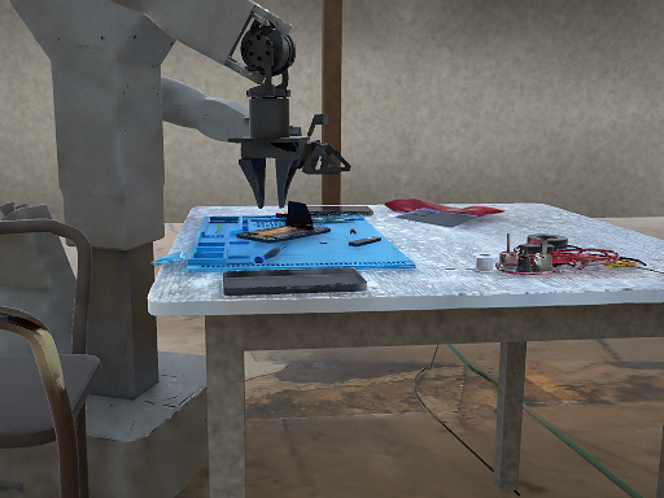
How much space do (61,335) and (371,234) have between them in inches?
31.79

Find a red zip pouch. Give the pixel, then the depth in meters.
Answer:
[484, 210], 1.398 meters

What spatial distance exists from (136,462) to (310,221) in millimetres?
626

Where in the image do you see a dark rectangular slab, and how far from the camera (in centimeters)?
(296, 217), 119.9 centimeters

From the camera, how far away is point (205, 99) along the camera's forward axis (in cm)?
171.3

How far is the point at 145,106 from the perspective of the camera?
1.54m

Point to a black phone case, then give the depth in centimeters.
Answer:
(272, 283), 86.9 centimeters

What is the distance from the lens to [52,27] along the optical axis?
144.5 cm

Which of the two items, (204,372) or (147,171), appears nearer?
(147,171)

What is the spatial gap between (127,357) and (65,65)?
0.63 metres

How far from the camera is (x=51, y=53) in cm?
145.7

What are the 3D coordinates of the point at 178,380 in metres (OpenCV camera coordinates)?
(-0.369, 0.316, 1.707)

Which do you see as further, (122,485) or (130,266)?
(130,266)

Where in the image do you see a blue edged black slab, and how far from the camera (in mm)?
[436, 218], 1376 mm

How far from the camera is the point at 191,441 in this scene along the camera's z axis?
5.256 ft

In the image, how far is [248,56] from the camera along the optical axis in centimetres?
96.3

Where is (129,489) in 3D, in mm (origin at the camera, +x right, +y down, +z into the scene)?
(-403, 477, 1412)

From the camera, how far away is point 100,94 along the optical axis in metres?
1.44

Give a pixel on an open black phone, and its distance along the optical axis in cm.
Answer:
(266,235), 112.7 cm

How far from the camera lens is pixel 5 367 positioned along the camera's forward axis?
124.4 centimetres

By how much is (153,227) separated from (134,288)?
0.14 meters
